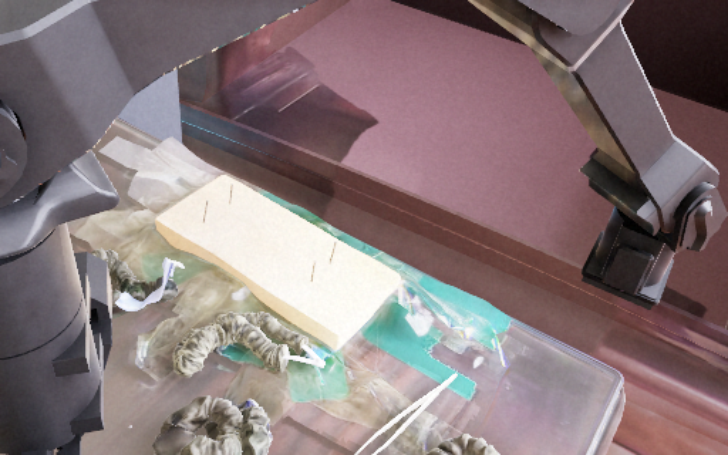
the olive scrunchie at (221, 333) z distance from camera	51.2cm.
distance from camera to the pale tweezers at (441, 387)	50.5cm.
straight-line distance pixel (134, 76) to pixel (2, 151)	5.1cm.
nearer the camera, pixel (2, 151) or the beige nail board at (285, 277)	Pixel (2, 151).
